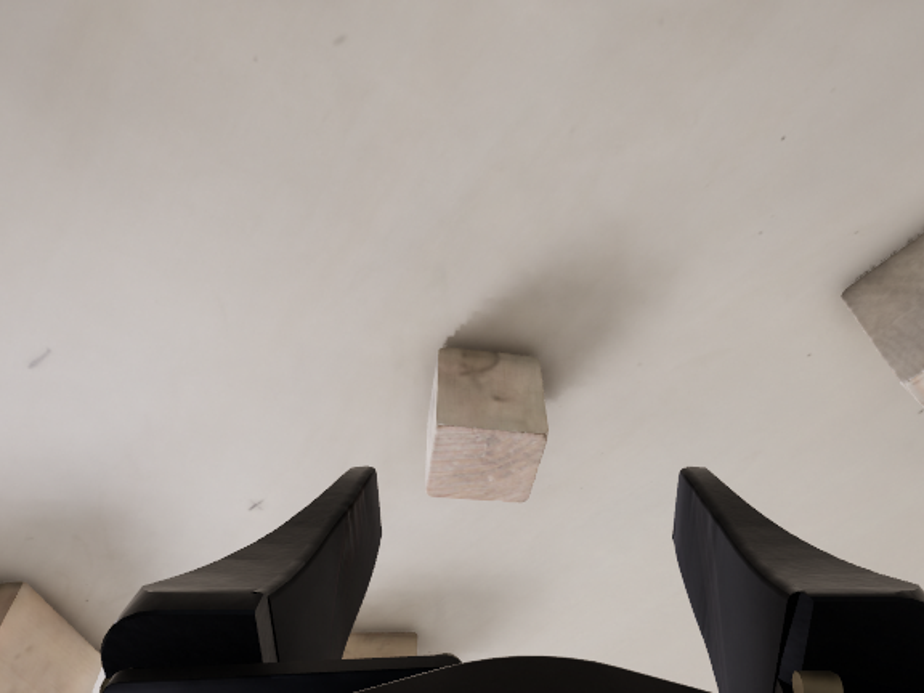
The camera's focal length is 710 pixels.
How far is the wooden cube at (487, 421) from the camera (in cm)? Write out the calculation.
True span ≈ 5.4 cm
Opposite edges: (481, 500), (494, 353)
Apparent span = √((494 - 481)² + (500 - 353)²) = 148 px
Distance = focal length × true span / apparent span = 710 × 5.4 / 148 = 25.9 cm
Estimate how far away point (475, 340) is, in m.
0.26
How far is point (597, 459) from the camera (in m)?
0.31
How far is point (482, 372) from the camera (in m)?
0.26
